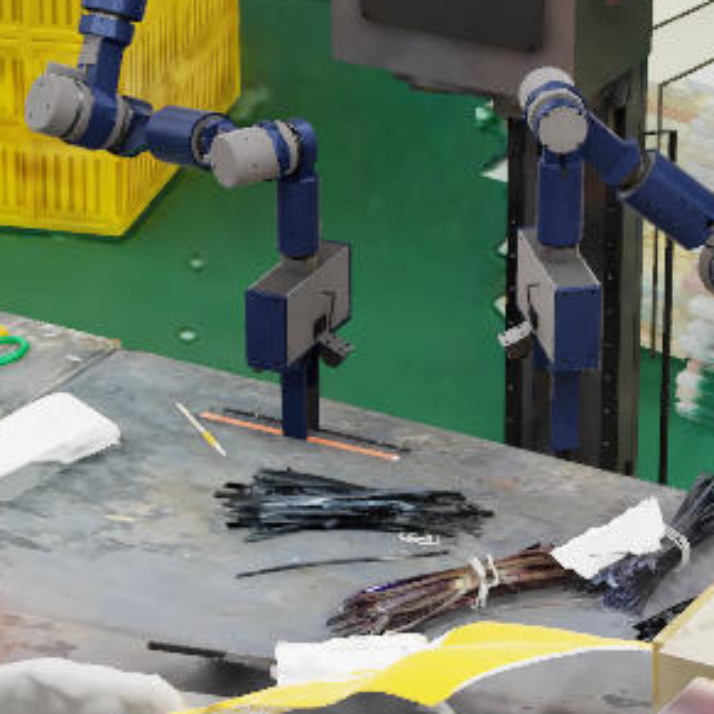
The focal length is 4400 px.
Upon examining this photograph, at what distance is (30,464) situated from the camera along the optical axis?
4392mm

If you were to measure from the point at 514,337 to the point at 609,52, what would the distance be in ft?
1.39

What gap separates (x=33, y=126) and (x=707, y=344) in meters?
1.75

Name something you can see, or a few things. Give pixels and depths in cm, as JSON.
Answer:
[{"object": "yellow bag", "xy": [342, 678], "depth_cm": 367.6}]

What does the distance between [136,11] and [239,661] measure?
0.88 meters

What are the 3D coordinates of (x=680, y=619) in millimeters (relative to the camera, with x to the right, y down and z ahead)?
(274, 222, 3723)

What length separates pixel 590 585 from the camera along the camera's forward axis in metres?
4.18

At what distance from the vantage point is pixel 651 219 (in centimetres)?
416.6

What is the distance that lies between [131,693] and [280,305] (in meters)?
0.72

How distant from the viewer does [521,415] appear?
16.132 ft

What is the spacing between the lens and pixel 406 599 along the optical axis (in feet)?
13.59

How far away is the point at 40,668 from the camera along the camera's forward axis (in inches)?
148.67

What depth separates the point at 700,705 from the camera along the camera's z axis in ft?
11.80

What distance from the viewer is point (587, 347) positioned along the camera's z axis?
411.2cm

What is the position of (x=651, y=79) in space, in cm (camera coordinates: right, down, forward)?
(41.2, -38.8, 615.1)
